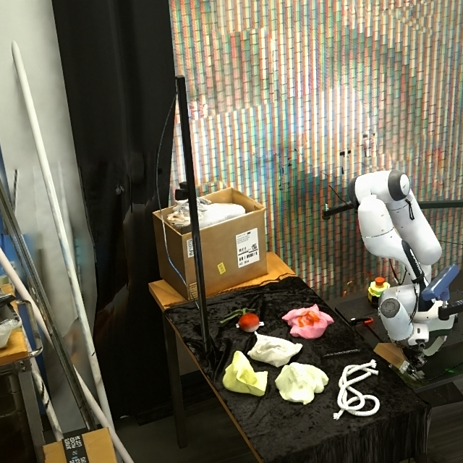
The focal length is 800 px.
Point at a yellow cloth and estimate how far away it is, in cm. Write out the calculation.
Location: (241, 383)
Edges: (226, 368), (266, 379)
Apparent size = √((266 - 226)² + (379 - 368)²) = 41 px
Actual size ≈ 14.6 cm
Depth = focal length · actual size / apparent size = 800 · 14.6 / 41 = 284.9 cm
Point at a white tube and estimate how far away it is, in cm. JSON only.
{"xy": [43, 165], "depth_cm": 316.5}
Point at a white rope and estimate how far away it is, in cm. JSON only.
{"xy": [343, 406], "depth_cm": 259.9}
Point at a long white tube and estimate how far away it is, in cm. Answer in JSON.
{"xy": [0, 257], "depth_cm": 324.7}
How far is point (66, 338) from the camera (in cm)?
365.7
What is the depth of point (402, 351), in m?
2.737
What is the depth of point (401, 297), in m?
2.710
